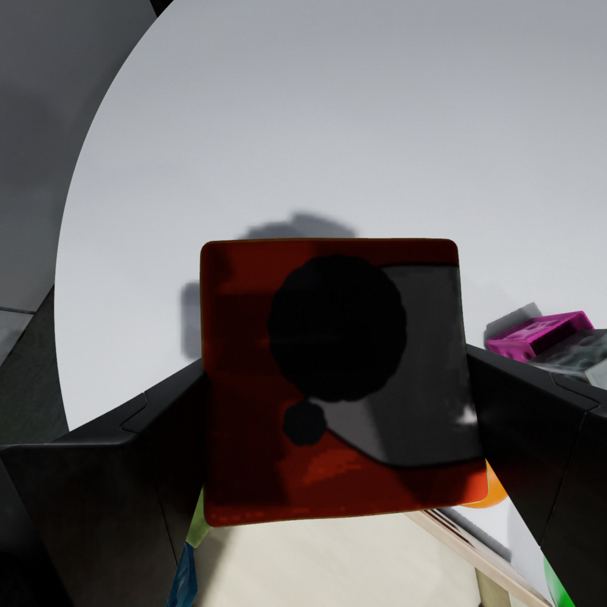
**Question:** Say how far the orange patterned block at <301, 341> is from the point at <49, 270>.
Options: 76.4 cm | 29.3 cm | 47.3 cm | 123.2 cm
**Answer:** 123.2 cm

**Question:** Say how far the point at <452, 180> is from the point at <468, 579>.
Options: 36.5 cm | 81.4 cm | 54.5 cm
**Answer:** 36.5 cm

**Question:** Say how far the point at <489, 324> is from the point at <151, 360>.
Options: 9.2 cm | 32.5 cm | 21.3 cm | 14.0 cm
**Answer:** 32.5 cm

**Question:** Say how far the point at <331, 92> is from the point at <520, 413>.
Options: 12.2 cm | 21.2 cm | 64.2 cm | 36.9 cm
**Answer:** 36.9 cm

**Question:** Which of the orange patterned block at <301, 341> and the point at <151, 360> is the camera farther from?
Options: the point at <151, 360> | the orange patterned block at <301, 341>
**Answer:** the point at <151, 360>

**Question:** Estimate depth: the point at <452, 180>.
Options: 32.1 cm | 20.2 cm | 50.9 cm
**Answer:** 32.1 cm

